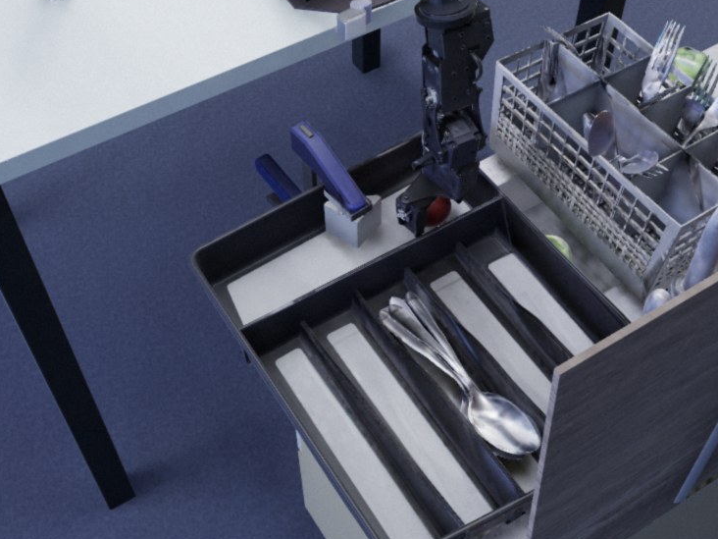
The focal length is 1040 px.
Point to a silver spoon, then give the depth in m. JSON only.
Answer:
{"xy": [507, 419], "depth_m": 0.895}

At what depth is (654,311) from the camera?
52.6cm

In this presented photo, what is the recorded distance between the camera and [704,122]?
99.4 centimetres

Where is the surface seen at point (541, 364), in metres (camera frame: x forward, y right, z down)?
(0.949, 0.167, 0.087)

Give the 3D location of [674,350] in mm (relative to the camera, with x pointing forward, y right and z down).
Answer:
(578, 176, 45)

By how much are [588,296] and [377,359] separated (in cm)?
20.1

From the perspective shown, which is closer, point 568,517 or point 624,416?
point 624,416

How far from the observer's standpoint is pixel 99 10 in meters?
1.030

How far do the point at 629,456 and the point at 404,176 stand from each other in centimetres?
47.1

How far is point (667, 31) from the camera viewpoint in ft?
3.331

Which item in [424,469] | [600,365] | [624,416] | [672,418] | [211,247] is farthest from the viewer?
[211,247]

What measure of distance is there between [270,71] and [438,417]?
37.1 cm

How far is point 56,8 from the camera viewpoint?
1032 mm

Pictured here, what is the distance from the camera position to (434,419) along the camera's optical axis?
91.6 cm

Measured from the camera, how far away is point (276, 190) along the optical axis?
3.723 feet

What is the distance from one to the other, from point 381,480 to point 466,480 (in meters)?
0.072

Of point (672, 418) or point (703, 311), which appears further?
point (672, 418)

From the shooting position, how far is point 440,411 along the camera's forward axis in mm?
897
